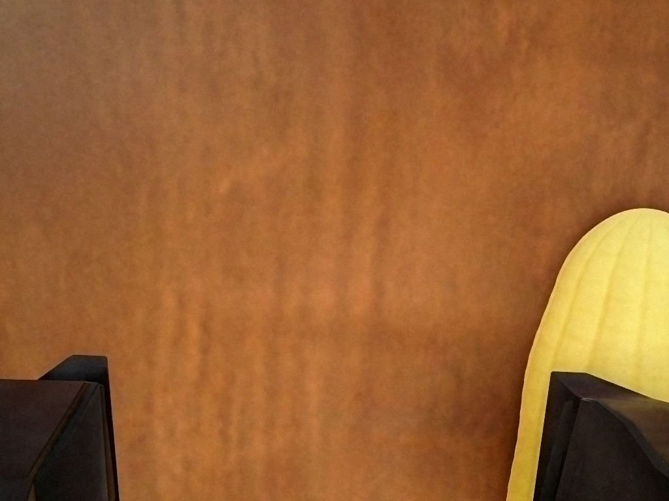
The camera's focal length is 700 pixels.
the spot at pixel <266, 145> distance from viewpoint: 0.13 m
distance from camera to the spot at pixel <305, 218>: 0.13 m
nearest pick (the spot at pixel <662, 336>, the spot at pixel <53, 183>): the spot at pixel <662, 336>
the spot at pixel <281, 175> depth from viewpoint: 0.13 m
depth of the spot at pixel <173, 104>: 0.13 m
